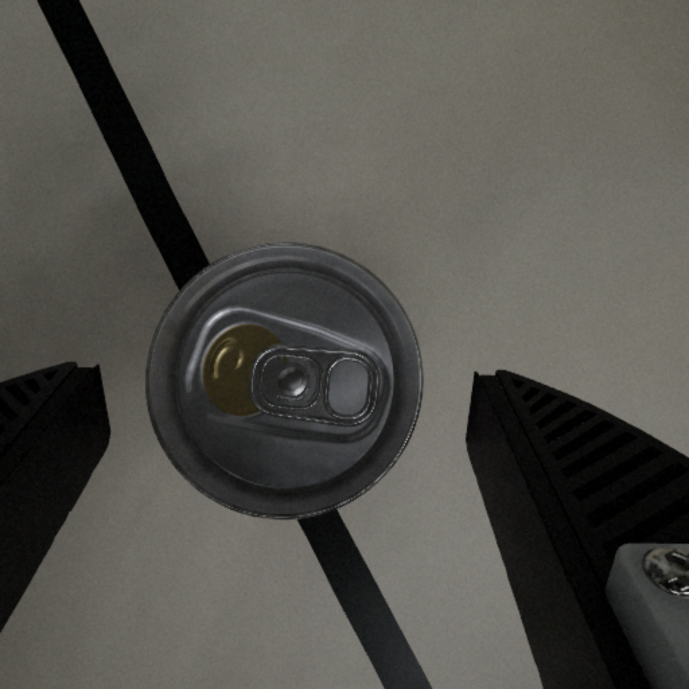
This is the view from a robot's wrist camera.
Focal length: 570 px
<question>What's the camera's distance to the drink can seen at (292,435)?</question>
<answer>113 millimetres</answer>
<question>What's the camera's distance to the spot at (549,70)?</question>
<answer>282 millimetres</answer>
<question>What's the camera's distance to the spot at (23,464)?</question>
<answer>95 millimetres</answer>
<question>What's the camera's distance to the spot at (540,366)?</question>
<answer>267 millimetres</answer>
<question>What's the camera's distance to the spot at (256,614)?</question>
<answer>252 millimetres</answer>
